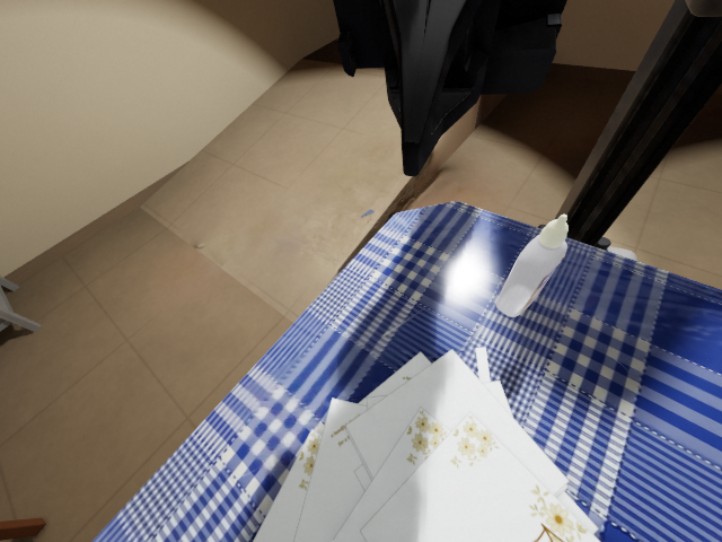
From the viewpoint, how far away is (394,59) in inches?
5.24

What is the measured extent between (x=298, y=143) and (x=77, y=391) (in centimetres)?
154.6

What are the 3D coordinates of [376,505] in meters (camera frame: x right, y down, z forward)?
(0.011, 0.172, 0.212)

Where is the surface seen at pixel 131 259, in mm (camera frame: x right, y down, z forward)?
(-1215, -65, 1507)

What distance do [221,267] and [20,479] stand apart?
0.948 meters

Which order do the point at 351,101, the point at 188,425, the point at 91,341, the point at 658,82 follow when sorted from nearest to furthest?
the point at 658,82 < the point at 188,425 < the point at 91,341 < the point at 351,101

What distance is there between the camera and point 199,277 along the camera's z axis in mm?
1369

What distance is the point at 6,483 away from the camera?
93.7 cm

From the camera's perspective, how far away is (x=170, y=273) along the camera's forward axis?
140.6 cm

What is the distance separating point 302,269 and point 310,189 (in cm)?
48.1

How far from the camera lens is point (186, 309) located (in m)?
1.263

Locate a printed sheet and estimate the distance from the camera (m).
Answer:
(451, 385), 0.255 m

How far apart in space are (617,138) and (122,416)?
5.382ft

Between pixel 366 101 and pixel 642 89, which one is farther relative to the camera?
pixel 366 101

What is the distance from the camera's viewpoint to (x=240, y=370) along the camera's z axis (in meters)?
1.065

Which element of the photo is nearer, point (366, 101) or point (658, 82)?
point (658, 82)

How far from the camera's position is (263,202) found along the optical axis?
1.539 metres

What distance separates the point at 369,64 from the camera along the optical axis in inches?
6.40
